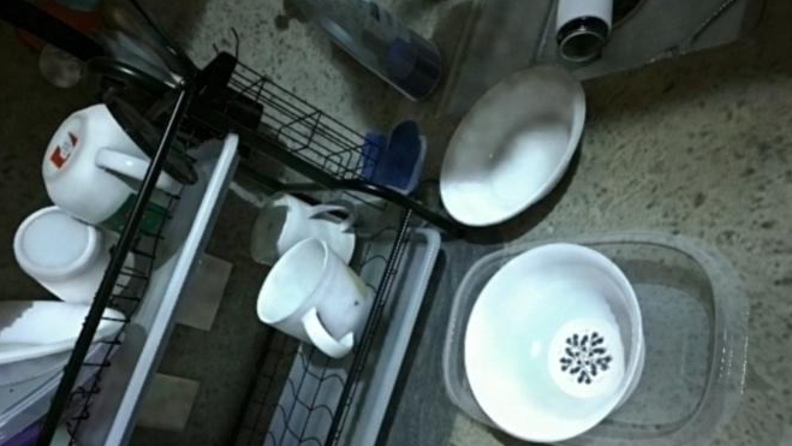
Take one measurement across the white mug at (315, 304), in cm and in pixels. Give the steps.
Real size: about 9.7 cm
Edges: (298, 338), (340, 257)
Apparent size = sqrt((340 - 298)^2 + (338 - 257)^2) = 91 px
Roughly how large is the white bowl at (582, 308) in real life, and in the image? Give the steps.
Real size: about 14.6 cm
Edges: (468, 384), (637, 300)
Apparent size = sqrt((637 - 468)^2 + (384 - 300)^2) = 189 px
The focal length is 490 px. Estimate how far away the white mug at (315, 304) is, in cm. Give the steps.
Distance = focal length * real size / apparent size = 490 * 9.7 / 91 = 52.2 cm
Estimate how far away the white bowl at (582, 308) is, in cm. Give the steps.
Distance = focal length * real size / apparent size = 490 * 14.6 / 189 = 37.9 cm
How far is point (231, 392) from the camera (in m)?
0.71
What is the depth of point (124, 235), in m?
0.38
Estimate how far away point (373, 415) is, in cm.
51.1
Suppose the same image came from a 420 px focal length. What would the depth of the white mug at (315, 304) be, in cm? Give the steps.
Distance = focal length * real size / apparent size = 420 * 9.7 / 91 = 44.8 cm
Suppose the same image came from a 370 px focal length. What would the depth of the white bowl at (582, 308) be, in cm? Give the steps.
Distance = focal length * real size / apparent size = 370 * 14.6 / 189 = 28.6 cm
